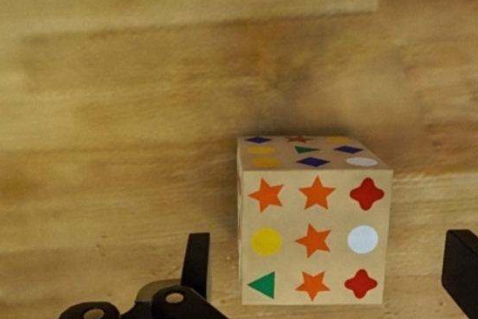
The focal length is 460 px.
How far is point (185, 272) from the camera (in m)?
0.128
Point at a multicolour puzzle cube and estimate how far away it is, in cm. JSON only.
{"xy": [312, 249], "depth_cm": 17.6}
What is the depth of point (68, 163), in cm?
22.9
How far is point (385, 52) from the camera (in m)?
0.214
